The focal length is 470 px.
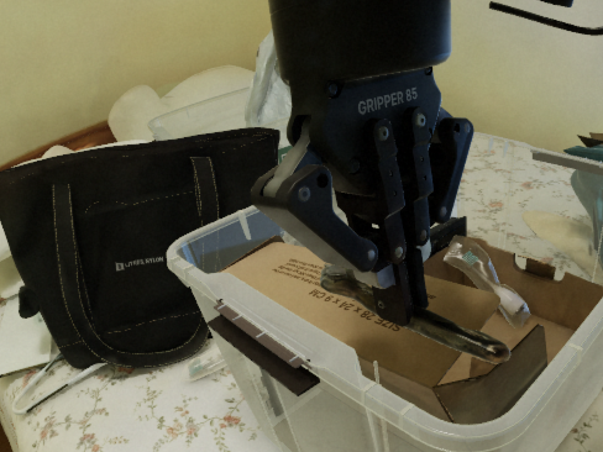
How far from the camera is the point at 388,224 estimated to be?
0.210m

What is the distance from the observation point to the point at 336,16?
0.164 meters

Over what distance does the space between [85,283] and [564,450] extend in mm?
717

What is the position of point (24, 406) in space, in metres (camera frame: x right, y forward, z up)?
(-0.481, 0.668, -0.264)

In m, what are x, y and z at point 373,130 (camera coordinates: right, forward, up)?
(0.028, 0.190, 0.039)

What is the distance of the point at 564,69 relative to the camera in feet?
4.542

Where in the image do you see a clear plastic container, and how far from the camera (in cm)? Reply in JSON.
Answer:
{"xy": [569, 225], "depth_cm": 62.0}

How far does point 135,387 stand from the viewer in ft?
2.202

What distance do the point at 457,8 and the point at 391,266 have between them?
5.780ft

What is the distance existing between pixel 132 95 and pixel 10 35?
61.9cm

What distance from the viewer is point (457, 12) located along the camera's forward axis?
1666 millimetres

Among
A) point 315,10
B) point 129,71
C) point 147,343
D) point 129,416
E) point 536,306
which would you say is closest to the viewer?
point 315,10

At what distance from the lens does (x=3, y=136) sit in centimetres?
166.2

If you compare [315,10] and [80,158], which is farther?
[80,158]

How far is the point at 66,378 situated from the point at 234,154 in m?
0.455

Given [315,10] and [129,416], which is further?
[129,416]

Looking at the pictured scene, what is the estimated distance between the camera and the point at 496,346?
203 mm

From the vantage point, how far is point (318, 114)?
0.597 feet
